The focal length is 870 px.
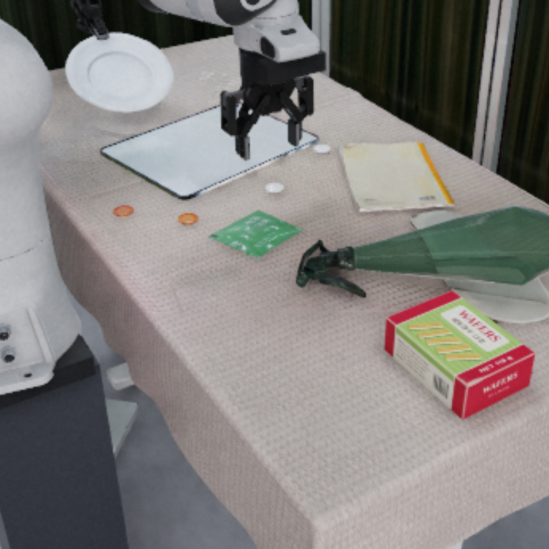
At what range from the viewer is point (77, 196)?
133.2 centimetres

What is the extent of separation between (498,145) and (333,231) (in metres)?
0.566

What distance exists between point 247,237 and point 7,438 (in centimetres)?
40.8

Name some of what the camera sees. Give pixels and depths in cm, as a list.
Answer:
- green packet [255, 237]: 121.4 cm
- cream book [374, 182]: 134.3 cm
- white plate [97, 66]: 154.0 cm
- green spray bottle [522, 260]: 105.4 cm

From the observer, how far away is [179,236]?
1.235 m

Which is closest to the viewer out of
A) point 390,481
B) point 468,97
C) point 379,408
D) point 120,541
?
point 390,481

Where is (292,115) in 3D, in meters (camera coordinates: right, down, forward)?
(0.025, -0.229, 1.243)

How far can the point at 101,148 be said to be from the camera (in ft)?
4.757

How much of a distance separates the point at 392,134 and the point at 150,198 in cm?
44.7

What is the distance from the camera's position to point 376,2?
1810 millimetres

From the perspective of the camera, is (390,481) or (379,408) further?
(379,408)

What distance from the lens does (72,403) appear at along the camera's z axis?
1.024 m

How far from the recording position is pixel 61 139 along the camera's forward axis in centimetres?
149.6

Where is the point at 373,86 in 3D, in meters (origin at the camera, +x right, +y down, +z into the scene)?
(0.220, -0.419, 1.918)

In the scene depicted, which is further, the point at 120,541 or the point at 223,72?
the point at 223,72

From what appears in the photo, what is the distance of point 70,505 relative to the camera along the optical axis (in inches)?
43.45

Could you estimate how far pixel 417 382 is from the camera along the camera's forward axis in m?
0.973

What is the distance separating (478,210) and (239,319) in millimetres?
428
